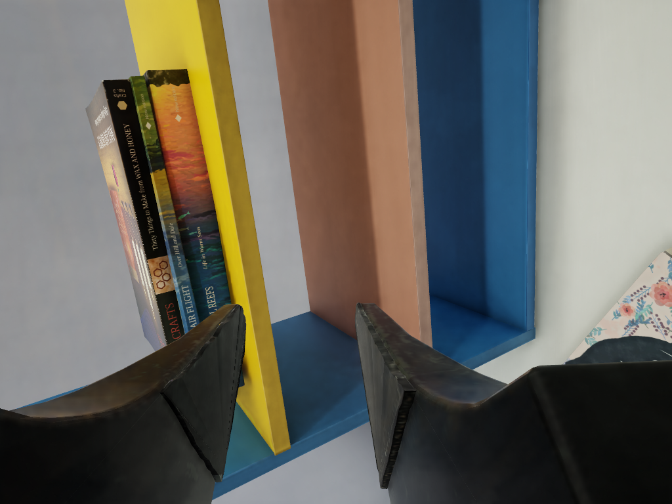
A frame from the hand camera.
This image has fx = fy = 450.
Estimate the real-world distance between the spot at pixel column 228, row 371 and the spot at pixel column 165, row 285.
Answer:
176 mm
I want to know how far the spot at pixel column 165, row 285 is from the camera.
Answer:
284 mm
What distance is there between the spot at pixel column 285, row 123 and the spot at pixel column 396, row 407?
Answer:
425 mm
